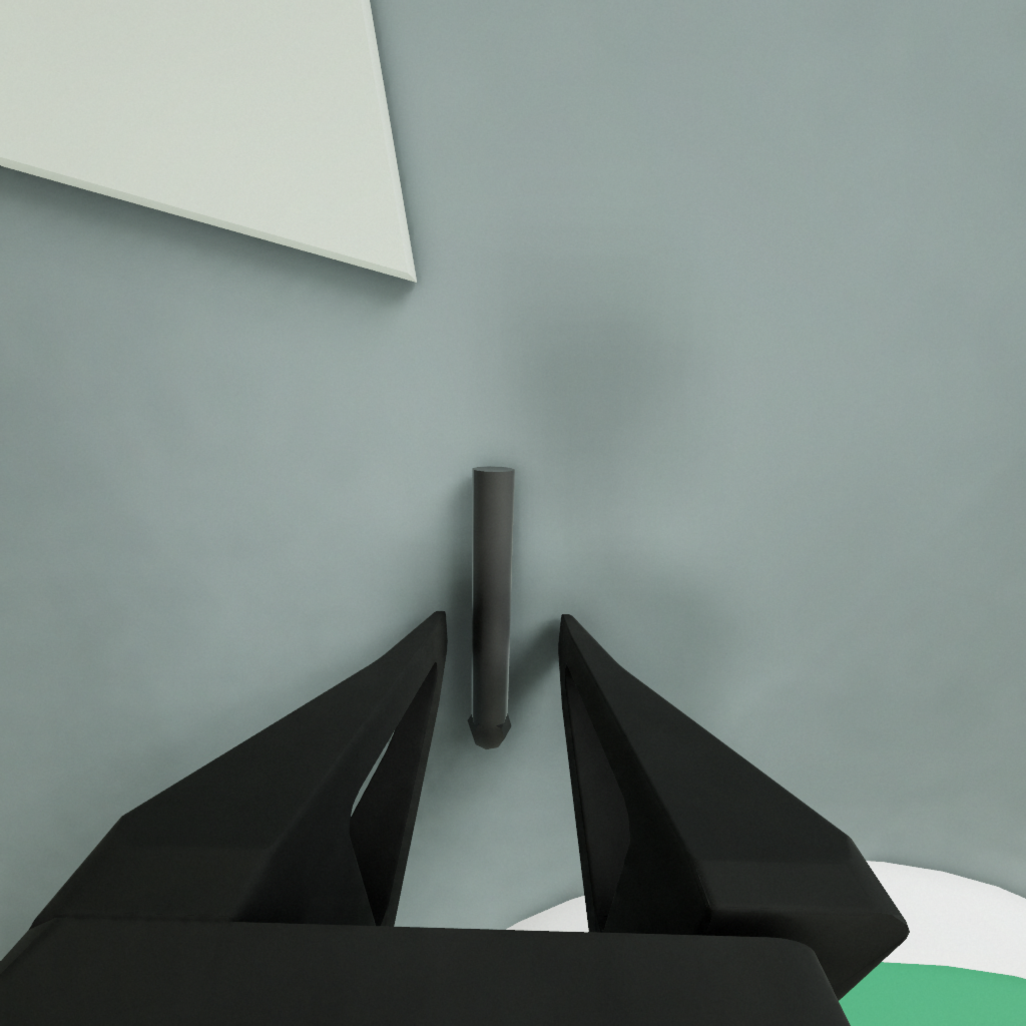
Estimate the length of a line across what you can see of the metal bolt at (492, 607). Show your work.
Actual size ~ 1.1 cm
Opposite edges: (471, 607), (510, 608)
Apparent size = sqrt((510 - 471)**2 + (608 - 607)**2) = 39 px
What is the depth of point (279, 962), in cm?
3.0
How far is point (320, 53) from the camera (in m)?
0.074
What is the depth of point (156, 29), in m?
0.073
